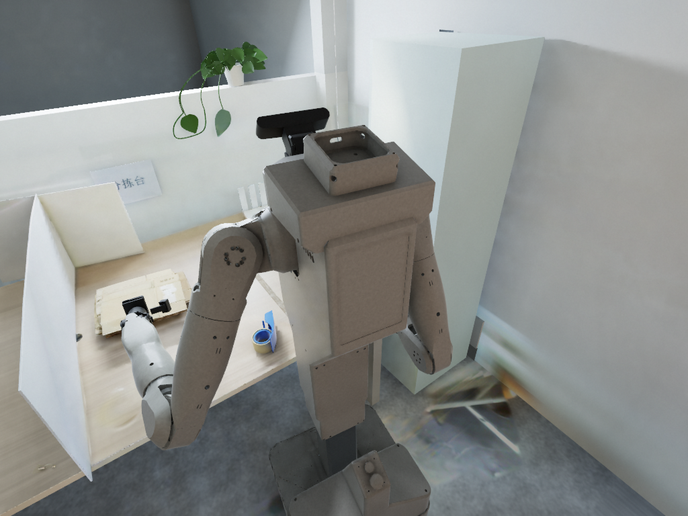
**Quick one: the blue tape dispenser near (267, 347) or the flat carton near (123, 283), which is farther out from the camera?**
the flat carton

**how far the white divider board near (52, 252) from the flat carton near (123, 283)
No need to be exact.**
31 cm

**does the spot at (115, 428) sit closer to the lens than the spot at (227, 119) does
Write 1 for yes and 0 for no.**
1

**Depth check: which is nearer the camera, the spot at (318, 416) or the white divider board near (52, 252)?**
the spot at (318, 416)

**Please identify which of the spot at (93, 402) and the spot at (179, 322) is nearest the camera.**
the spot at (93, 402)

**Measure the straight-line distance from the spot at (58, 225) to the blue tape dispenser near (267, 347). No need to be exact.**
121 cm

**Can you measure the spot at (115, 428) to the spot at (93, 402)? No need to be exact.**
15 cm

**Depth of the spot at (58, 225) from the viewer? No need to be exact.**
175 cm

